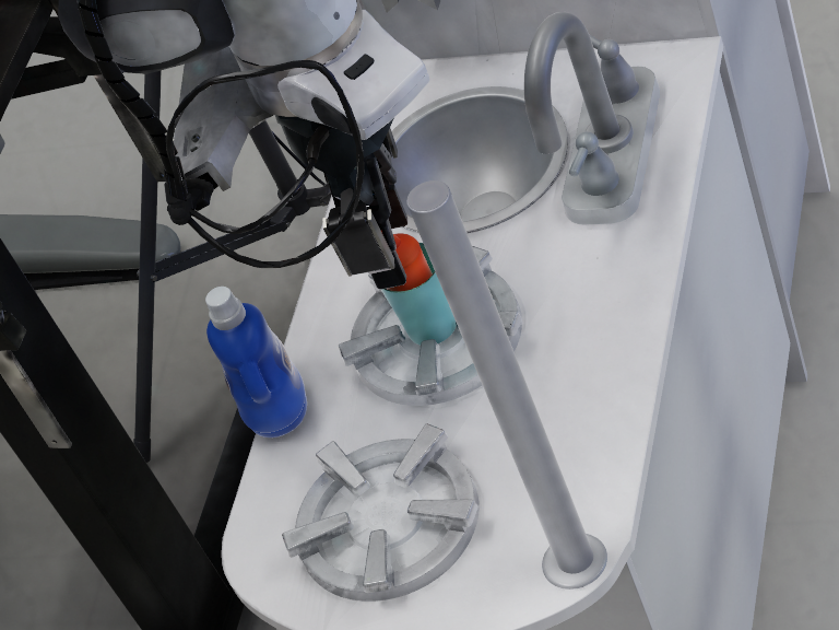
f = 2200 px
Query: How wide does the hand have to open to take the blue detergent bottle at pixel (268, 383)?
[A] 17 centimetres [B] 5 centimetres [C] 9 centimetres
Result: B
